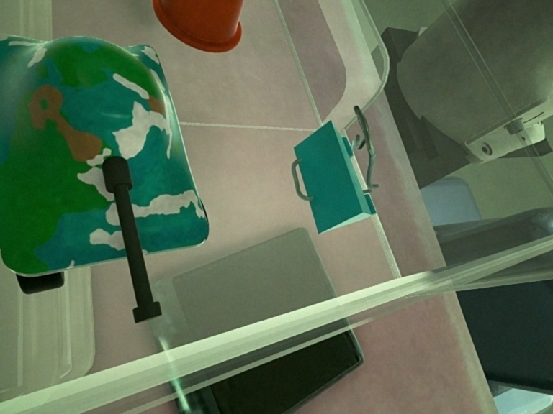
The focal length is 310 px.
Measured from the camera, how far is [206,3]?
0.303 ft

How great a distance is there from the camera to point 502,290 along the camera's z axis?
14.90 inches

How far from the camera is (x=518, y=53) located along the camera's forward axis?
10.12 inches

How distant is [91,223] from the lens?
0.05 m

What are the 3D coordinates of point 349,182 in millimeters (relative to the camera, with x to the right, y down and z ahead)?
(21, -7, 90)

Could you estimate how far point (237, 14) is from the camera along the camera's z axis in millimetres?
101

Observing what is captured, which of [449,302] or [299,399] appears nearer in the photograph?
[299,399]

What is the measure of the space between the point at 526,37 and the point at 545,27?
0.040ft

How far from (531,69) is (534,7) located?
4.8 cm

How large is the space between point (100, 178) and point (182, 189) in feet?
0.05

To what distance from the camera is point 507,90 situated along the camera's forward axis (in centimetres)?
27.8

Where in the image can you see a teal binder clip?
(323,190)

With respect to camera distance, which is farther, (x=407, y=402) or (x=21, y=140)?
(x=407, y=402)

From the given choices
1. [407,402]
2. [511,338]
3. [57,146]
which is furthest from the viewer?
[511,338]

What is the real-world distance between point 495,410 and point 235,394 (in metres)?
0.22

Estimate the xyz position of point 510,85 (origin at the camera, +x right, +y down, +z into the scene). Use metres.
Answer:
(0.208, -0.109, 0.275)

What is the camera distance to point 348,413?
0.685ft

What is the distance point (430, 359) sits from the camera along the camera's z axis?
0.24 meters
